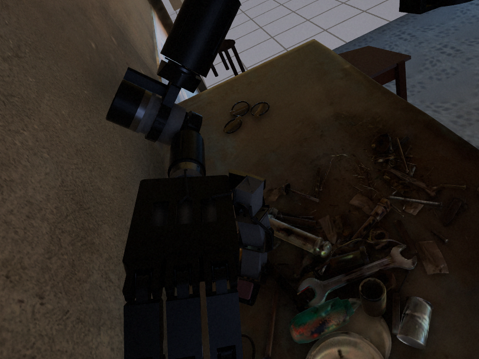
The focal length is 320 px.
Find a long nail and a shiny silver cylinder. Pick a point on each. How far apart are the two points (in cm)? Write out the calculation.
Long nail: at (268, 356), depth ≈ 37.7 cm
Shiny silver cylinder: at (413, 338), depth ≈ 32.7 cm
Gap in the image plane ≈ 15.5 cm
Depth gap = 37.7 - 32.7 = 5.0 cm
Distance = √(gap in the image plane² + depth gap²) = √(15.5² + 5.0²) = 16.3 cm
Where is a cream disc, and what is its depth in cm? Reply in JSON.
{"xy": [353, 350], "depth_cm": 35.0}
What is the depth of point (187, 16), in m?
0.464
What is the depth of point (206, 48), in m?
0.478
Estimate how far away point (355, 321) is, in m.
0.380
